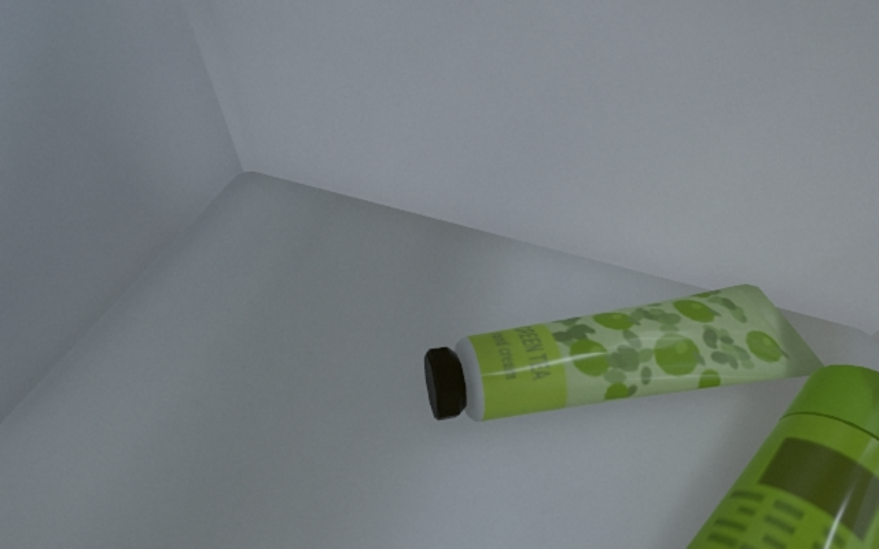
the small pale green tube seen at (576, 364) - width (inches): 1.1
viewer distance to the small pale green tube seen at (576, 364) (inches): 5.6
